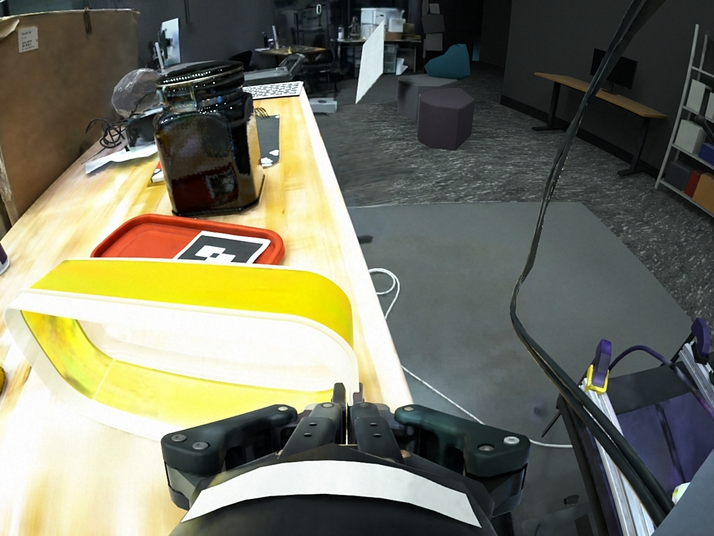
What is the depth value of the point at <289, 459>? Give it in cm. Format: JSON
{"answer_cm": 6.0}
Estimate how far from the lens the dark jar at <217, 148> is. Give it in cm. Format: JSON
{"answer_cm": 37.6}
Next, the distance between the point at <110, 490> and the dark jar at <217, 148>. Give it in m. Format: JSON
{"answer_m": 0.347}
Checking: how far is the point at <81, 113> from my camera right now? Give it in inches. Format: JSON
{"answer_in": 26.3}
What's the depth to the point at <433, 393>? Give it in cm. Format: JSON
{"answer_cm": 131.5}
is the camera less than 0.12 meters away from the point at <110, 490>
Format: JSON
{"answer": false}
